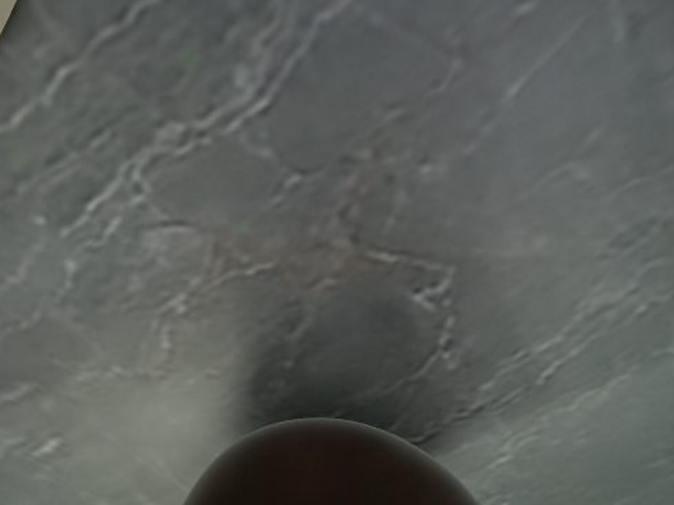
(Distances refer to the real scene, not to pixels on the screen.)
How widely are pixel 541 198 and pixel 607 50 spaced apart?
25mm

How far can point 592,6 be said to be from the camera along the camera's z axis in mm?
75

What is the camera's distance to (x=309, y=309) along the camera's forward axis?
0.306 ft

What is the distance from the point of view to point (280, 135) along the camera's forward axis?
0.263ft

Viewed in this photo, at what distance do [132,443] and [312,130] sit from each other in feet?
0.29

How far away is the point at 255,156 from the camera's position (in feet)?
0.27

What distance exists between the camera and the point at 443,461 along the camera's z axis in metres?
0.11

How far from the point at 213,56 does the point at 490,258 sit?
0.06m

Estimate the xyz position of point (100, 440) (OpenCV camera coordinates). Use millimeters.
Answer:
(-59, 47, 105)

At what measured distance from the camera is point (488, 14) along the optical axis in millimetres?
75

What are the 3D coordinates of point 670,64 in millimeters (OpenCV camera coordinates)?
(55, -31, 79)

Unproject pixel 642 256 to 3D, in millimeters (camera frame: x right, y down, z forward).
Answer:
(61, 1, 91)

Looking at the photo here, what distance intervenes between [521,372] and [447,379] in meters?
0.02

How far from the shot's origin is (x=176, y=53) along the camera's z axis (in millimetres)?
75

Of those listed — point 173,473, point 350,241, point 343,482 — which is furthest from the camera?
point 173,473

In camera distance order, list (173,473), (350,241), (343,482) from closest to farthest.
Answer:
1. (343,482)
2. (350,241)
3. (173,473)

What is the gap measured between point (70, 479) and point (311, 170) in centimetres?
10.3

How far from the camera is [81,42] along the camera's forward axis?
0.241 feet

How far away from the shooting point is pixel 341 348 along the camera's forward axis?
97 mm

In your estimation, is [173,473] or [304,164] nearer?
[304,164]

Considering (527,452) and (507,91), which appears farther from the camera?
(527,452)

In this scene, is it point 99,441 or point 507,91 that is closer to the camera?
point 507,91

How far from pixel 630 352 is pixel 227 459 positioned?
0.09 metres
